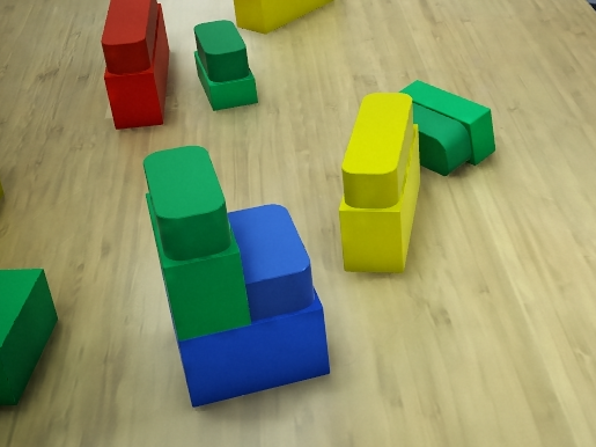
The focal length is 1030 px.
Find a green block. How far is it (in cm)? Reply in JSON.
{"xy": [204, 286], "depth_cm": 42.4}
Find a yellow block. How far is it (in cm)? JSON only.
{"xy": [377, 243], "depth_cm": 52.7}
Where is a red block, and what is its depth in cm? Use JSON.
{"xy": [134, 21], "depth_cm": 68.4}
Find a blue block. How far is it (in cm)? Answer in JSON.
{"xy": [296, 306], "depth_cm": 44.7}
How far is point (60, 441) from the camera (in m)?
0.441
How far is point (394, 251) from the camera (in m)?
0.529
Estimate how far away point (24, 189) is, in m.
0.621
